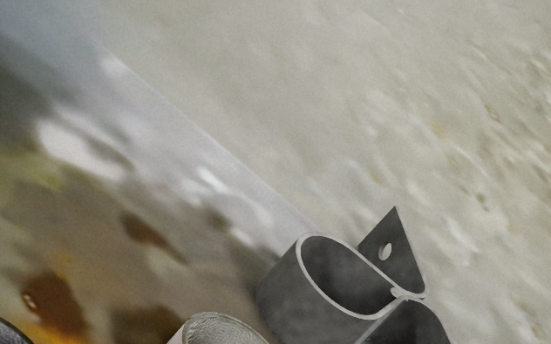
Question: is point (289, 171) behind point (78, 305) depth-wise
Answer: Yes.

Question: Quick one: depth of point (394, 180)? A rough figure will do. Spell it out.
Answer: Sixty-one centimetres.

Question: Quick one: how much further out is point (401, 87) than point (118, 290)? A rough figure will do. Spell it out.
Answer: Twenty-three centimetres.

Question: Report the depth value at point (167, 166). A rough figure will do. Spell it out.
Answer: Fifty-one centimetres.

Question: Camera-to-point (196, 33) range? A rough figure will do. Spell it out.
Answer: Fifty-nine centimetres.

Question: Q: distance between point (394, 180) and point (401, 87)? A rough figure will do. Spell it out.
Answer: Eight centimetres.

